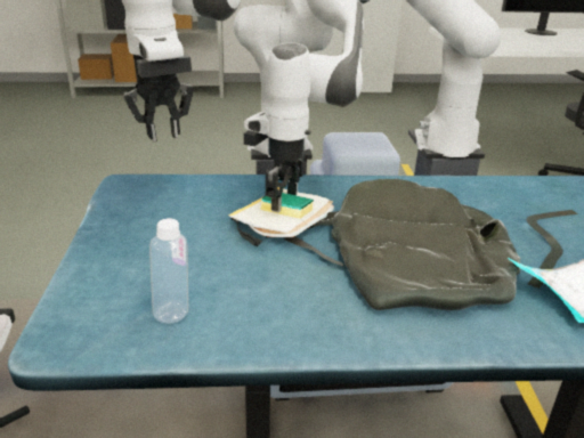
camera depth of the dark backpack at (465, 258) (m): 1.095
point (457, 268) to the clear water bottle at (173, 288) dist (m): 0.531
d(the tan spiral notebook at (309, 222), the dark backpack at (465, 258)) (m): 0.328
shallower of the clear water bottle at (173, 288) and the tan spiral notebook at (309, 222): clear water bottle
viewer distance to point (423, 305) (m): 0.972
